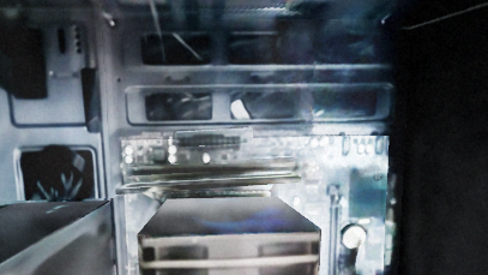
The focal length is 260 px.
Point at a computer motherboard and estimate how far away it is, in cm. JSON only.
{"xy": [205, 226], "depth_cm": 12.8}
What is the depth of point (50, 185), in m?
0.209
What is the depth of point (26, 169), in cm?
20.7
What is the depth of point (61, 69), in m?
0.201
